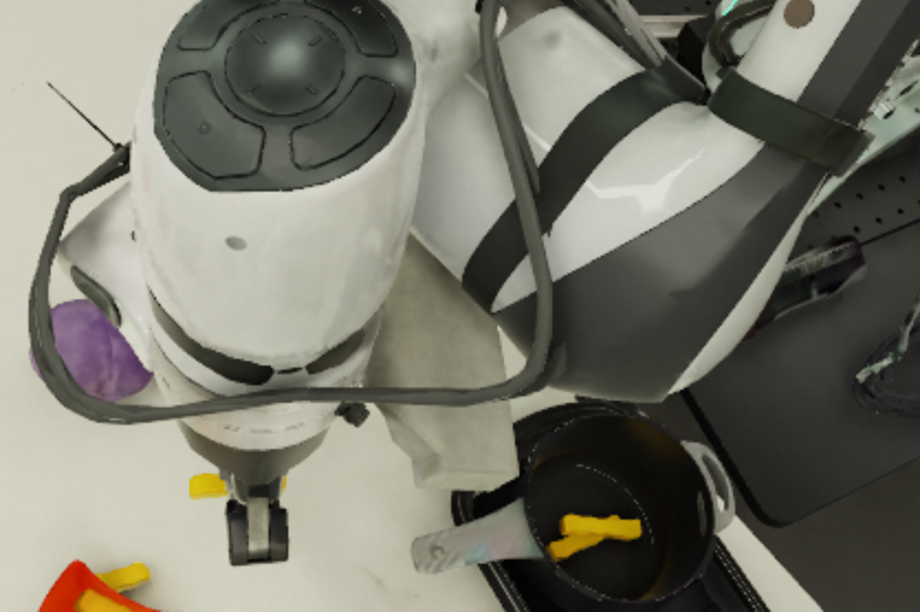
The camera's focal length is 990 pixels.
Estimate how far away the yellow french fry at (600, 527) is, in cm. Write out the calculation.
Physical size ≈ 5.4 cm
Edge pixels: (559, 524), (639, 530)
Size in pixels = √((639 − 559)² + (530 − 524)²) = 80 px
Depth = focal length × physical size / size in pixels = 990 × 5.4 / 80 = 66.8 cm
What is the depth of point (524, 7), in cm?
32.3
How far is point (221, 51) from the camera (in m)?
0.258
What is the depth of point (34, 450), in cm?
64.6
